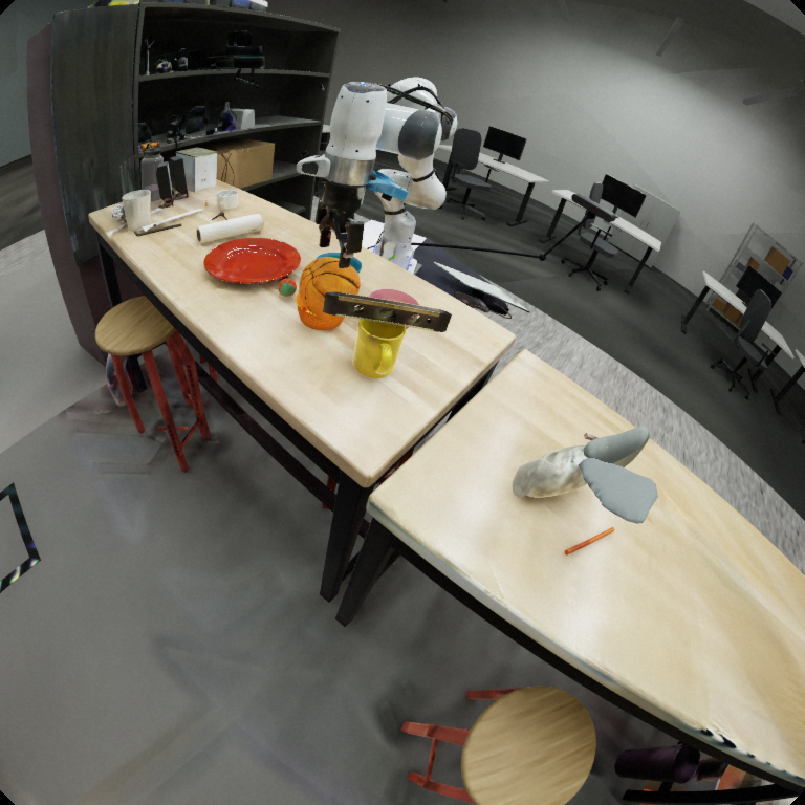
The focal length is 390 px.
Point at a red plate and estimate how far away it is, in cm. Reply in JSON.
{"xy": [247, 264], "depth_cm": 91.2}
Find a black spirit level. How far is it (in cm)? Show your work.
Position in the image: (340, 302)
Edge pixels: (324, 301), (449, 321)
Span in the image = √((449 - 324)² + (321 - 301)²) = 127 px
Actual span ≈ 23.1 cm
Depth = focal length · actual span / span in the image = 390 · 23.1 / 127 = 70.9 cm
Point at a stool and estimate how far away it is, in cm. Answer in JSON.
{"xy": [128, 317], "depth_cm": 112.8}
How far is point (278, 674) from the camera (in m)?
1.049
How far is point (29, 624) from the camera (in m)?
0.814
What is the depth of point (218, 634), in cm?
108.9
